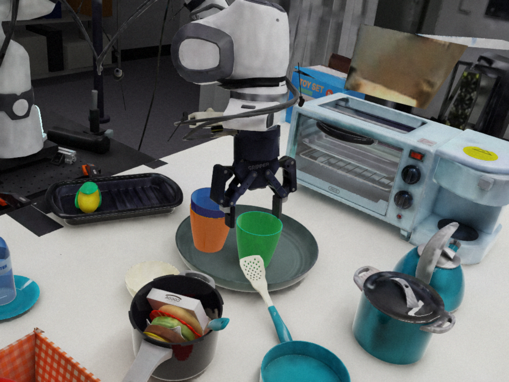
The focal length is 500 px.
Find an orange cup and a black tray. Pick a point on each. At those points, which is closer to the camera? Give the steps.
Orange cup: pixel (207, 236), depth ≈ 84.0 cm
Black tray: pixel (146, 194), depth ≈ 103.3 cm
Comparison: 84.0 < 103.3
Closer: orange cup
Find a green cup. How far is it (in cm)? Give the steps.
Pixel: (258, 238)
Edges: (236, 231), (277, 244)
Span in the image = √((277 − 236)² + (244 − 231)²) = 43 px
True span ≈ 7.1 cm
Distance from the camera = focal length × true span / span in the image = 500 × 7.1 / 43 = 82.6 cm
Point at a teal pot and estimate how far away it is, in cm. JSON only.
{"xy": [369, 328], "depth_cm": 68.9}
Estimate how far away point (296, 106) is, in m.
1.063
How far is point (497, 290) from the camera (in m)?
0.885
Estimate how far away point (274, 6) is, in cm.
69.7
